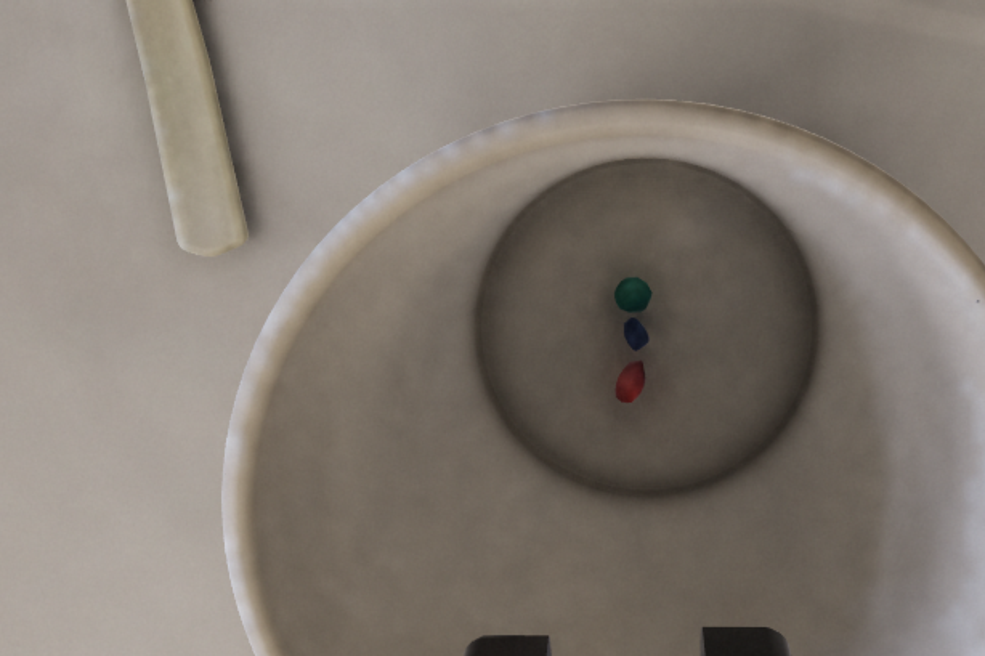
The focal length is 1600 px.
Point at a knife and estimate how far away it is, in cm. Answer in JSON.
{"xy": [202, 226], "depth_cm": 26.7}
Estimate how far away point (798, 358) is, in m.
0.27
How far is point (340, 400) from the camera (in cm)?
19.3
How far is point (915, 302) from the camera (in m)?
0.19
